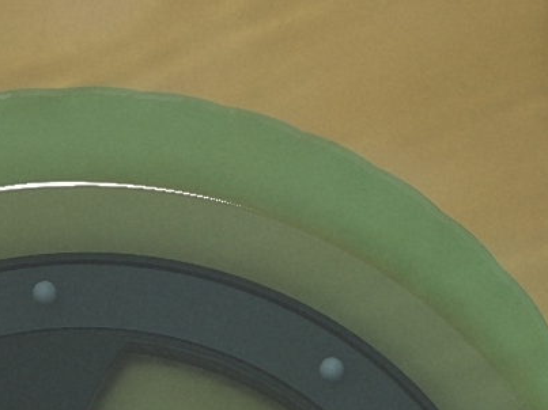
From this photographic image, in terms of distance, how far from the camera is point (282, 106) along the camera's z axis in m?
0.888

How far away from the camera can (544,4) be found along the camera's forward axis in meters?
0.899

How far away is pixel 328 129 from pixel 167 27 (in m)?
0.041

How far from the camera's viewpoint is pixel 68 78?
35.09 inches

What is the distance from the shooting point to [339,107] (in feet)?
2.911

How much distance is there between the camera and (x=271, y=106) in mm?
888

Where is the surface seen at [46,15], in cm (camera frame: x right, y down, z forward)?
(-4.7, -3.9, 89.9)

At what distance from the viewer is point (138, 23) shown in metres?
0.898

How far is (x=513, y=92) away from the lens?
889 mm

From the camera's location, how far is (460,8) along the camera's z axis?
0.899 meters

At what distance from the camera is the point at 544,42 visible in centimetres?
89.4

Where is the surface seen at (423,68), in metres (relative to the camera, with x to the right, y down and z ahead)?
(0.031, -0.028, 0.892)

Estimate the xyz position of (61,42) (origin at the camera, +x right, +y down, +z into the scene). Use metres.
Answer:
(-0.044, -0.034, 0.895)

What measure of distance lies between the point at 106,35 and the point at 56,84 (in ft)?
0.051
